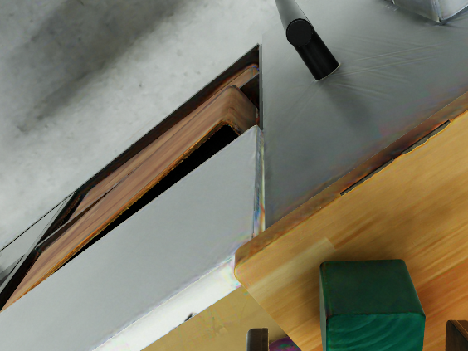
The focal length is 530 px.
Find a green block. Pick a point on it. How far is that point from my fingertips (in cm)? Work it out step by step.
Where the fingertips would meet: pixel (358, 346), depth: about 16.5 cm
Green block: pixel (370, 331), depth: about 15.8 cm
Forward = object depth - fingertip depth = 15.8 - 16.5 = -0.7 cm
Right of the fingertips: about 0.2 cm
Down from the fingertips: about -0.7 cm
Straight-line distance = sqrt(forward^2 + right^2 + down^2) = sqrt((-0.7)^2 + 0.2^2 + (-0.7)^2) = 1.0 cm
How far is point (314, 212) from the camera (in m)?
0.176
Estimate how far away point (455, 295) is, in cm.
18.7
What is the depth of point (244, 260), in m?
0.183
